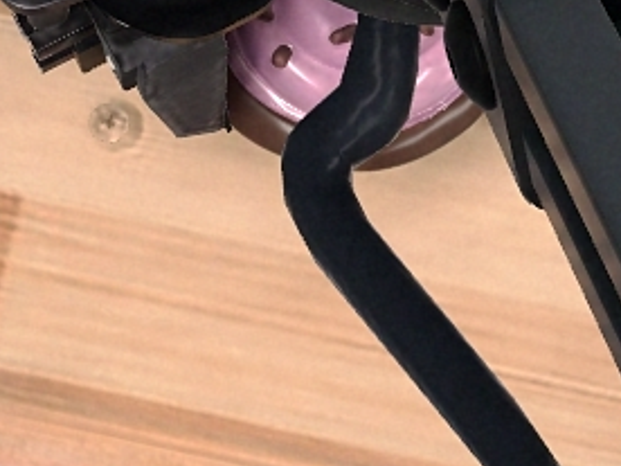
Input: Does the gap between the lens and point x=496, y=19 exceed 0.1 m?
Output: yes
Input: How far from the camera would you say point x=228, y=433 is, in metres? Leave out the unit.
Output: 0.487
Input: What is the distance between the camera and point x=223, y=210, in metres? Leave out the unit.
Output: 0.496
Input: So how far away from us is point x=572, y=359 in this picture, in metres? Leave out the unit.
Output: 0.489
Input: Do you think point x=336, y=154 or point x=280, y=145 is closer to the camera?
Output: point x=336, y=154
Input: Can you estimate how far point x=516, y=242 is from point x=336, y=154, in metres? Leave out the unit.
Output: 0.223
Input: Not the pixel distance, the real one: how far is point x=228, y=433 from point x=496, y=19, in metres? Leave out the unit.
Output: 0.283
